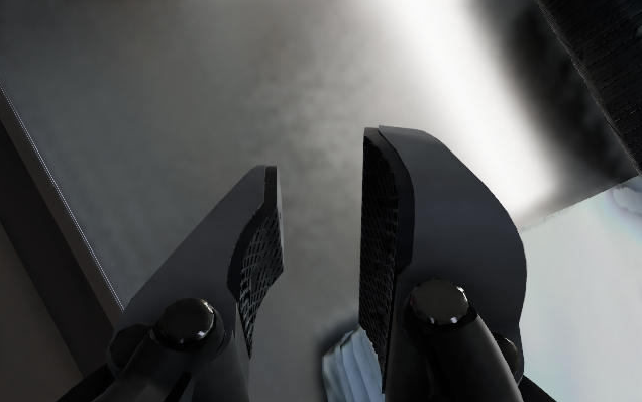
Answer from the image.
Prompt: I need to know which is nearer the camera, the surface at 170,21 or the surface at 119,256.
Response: the surface at 119,256

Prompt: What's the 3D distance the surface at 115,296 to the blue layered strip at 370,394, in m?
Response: 0.116 m

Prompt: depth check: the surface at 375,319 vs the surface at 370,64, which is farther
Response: the surface at 370,64

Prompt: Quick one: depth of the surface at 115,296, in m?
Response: 0.219 m

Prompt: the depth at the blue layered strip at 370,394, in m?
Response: 0.243 m

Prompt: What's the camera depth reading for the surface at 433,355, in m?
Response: 0.074 m

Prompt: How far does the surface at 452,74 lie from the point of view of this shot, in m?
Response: 0.375 m

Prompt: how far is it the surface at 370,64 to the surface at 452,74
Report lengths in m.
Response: 0.070 m

